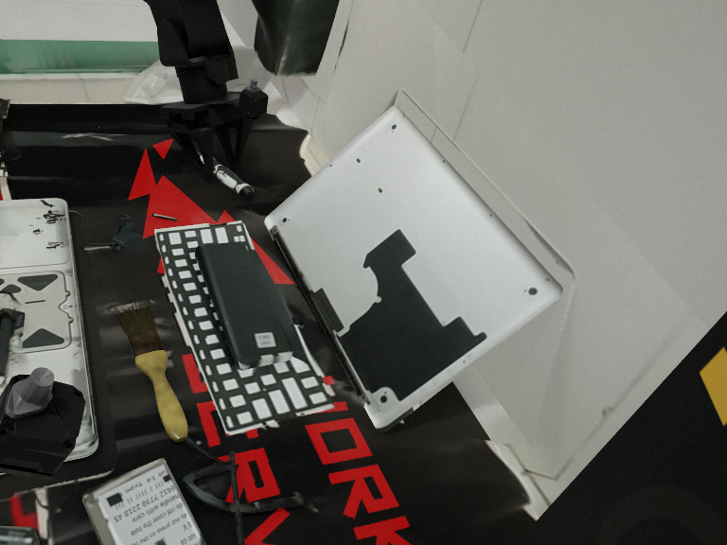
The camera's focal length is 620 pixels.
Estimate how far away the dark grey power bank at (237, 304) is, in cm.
68.8
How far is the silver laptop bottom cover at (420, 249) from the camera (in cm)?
66.8
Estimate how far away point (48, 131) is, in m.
0.833
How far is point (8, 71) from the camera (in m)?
0.898
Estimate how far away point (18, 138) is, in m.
0.806
